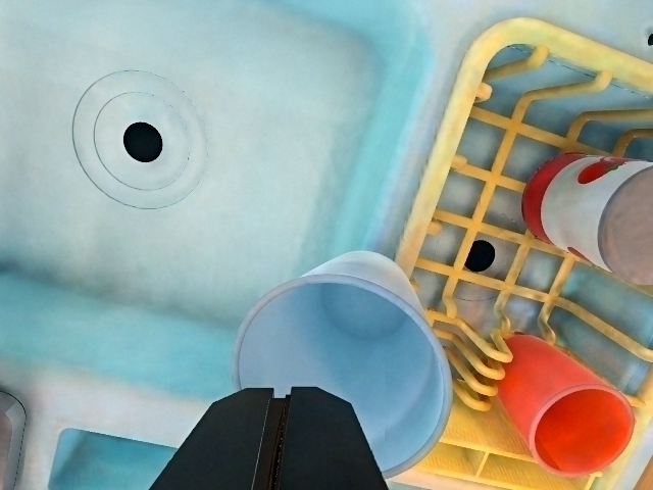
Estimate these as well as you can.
**Question:** Please tell me how far I should go up or down in the gripper's frame to center on the yellow dish rack at (482, 458). Tell me briefly.
**Answer:** It's 0.081 m down.

**Question:** Does the extended centerline of the gripper come within 0.026 m of the point at (249, 292)? Write 1 for yes and 0 for no.
**Answer:** 0

**Question:** Where's the red cup at (563, 402) relative to the claw, left or right? Tell me briefly.
**Answer:** That's right.

**Question:** How far would my fingertips travel in a straight line to get to the point at (468, 198)? Tell me briefly.
**Answer:** Looks like 0.169 m.

